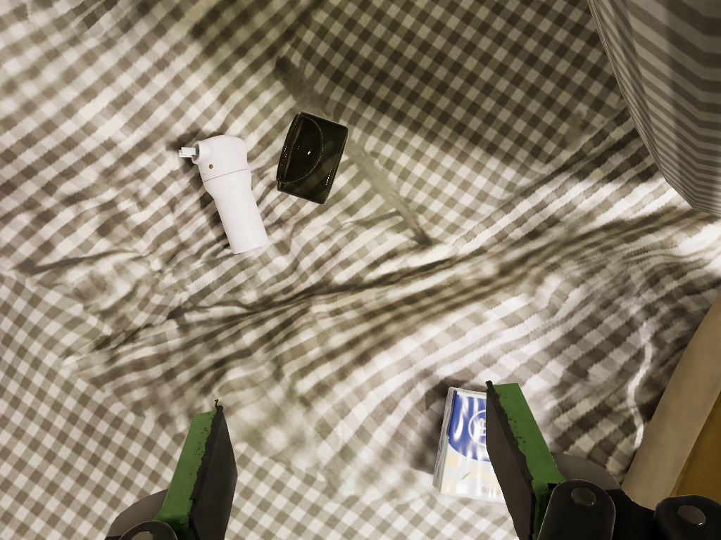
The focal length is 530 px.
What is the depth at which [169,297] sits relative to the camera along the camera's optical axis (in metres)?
0.487

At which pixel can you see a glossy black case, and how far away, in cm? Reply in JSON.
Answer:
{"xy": [314, 175], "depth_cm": 47.1}

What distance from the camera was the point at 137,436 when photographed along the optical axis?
0.441 m

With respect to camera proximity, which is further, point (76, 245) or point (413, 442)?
point (76, 245)

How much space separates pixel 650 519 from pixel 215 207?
18.38 inches

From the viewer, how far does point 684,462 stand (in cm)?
34.0

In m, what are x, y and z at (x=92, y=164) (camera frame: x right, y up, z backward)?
(-0.235, 0.092, -0.465)

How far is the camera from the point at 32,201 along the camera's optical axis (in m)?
0.452

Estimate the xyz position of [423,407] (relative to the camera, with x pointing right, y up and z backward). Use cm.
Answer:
(4.6, -10.0, -38.7)

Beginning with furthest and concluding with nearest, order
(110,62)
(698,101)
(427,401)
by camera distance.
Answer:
1. (110,62)
2. (427,401)
3. (698,101)

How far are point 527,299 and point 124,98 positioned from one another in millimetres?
381

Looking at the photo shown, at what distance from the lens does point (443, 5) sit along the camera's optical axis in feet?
1.572

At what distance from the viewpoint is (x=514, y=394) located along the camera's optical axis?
141 mm

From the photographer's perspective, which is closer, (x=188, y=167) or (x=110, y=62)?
(x=110, y=62)

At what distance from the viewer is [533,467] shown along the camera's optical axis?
11.8 centimetres

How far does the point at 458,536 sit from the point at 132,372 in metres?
0.298

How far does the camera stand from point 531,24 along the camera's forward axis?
473 millimetres

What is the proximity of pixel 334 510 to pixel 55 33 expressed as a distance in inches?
17.70
